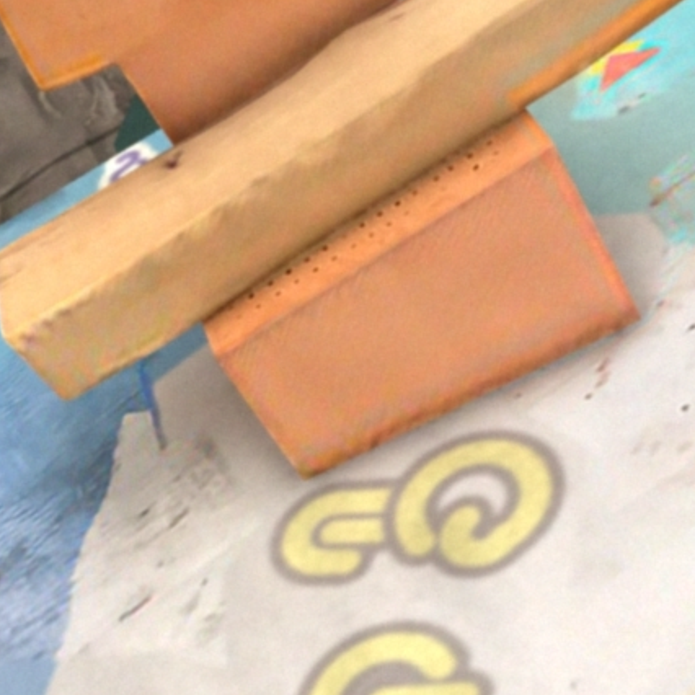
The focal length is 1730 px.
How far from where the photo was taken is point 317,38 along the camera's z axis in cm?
49.4

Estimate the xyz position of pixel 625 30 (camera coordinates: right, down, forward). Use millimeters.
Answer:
(74, -85, 468)

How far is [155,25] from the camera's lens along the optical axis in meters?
0.478

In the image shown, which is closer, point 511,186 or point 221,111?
point 511,186

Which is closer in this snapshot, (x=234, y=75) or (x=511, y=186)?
(x=511, y=186)

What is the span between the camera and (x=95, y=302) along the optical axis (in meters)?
0.467

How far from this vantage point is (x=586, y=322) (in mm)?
487

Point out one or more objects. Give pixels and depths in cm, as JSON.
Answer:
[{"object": "small orange wooden block", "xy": [460, 245], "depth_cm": 46.6}]

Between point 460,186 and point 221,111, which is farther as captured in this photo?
point 221,111

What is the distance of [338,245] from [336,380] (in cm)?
3.7

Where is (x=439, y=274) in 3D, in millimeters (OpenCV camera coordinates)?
(25, -20, 469)

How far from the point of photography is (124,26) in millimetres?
475

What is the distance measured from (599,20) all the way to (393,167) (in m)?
0.066

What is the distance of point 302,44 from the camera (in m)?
0.494

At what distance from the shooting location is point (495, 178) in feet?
1.509

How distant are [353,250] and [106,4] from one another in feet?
0.308

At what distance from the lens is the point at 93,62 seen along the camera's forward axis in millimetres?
478

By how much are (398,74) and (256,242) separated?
5.9cm
